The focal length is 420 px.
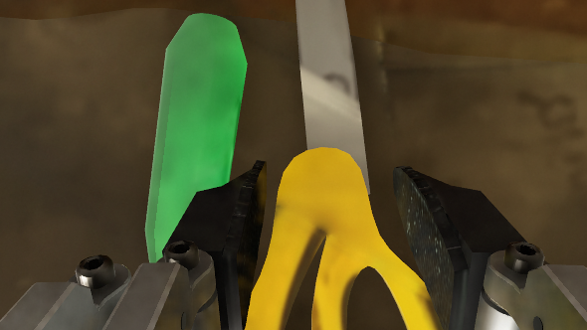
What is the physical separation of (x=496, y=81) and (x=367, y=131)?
0.149 feet

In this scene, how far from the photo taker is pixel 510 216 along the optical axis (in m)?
0.132

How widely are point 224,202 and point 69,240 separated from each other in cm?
7.2

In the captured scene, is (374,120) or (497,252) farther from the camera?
(374,120)

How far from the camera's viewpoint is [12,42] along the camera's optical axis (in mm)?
145

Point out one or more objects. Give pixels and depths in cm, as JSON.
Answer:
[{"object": "yellow handled scissors", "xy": [334, 186], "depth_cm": 12.8}]

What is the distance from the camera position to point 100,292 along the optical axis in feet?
0.207

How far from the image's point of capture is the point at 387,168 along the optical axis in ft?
0.442

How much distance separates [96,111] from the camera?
14.0 centimetres

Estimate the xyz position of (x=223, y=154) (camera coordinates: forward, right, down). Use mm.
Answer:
(121, -20, -3)

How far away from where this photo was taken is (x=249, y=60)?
5.56 inches

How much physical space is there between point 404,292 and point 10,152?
135mm

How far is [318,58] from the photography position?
13.7 cm

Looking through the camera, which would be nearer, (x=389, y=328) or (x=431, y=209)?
(x=431, y=209)

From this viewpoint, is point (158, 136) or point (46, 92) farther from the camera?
point (46, 92)

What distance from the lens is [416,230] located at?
0.103m

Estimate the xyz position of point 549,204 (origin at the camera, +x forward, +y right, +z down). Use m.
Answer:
(0.132, 0.080, 0.012)

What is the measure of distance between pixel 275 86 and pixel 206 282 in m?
0.085
